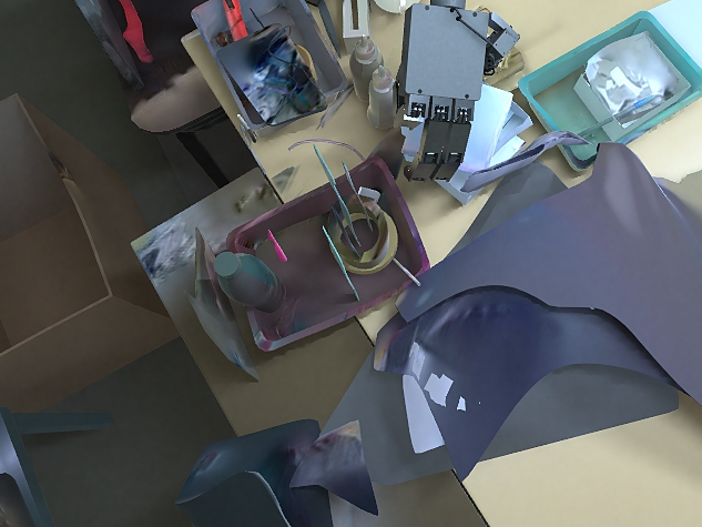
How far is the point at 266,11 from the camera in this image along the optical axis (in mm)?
1058

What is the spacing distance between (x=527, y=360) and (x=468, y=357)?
0.244 feet

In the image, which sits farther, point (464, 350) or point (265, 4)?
point (265, 4)

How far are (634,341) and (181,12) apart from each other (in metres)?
1.043

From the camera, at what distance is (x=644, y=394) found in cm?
83.6

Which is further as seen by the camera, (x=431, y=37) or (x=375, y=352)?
(x=375, y=352)

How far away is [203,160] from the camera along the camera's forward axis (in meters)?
1.540

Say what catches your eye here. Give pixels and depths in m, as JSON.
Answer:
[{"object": "green bottle", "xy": [248, 281], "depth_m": 0.775}, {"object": "grey pointed sheet", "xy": [222, 318], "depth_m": 0.872}]

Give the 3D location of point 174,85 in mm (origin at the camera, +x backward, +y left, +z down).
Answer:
(-1214, 343, -346)

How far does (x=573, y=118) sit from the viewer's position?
97.4 centimetres

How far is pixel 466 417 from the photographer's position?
2.502ft

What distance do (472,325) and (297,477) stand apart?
321mm

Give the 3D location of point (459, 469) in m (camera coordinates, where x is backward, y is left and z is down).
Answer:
(-0.743, -0.132, 0.251)

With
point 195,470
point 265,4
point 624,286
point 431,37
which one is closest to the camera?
point 431,37

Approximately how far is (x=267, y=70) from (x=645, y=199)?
0.584 m

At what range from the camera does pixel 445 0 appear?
707mm

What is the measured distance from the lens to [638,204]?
0.831 m

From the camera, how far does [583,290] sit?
0.775 meters
